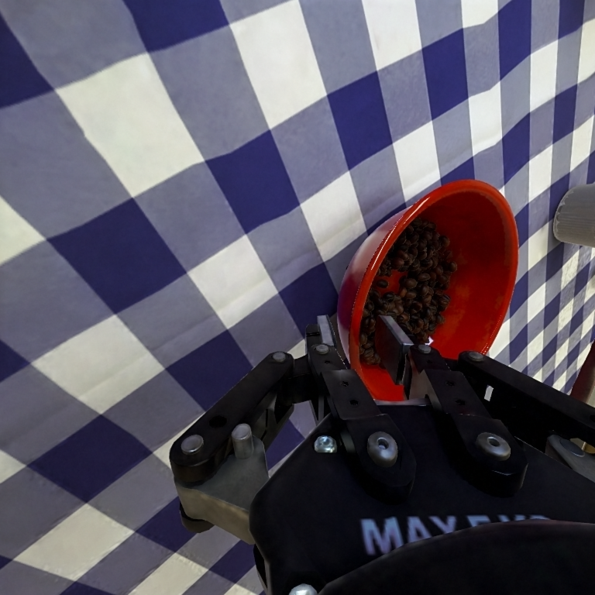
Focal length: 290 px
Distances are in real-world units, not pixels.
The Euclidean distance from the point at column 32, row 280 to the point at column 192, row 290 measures 68mm.
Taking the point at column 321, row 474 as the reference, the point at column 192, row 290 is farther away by 94mm.
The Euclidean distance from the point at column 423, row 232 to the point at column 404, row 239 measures 25mm.
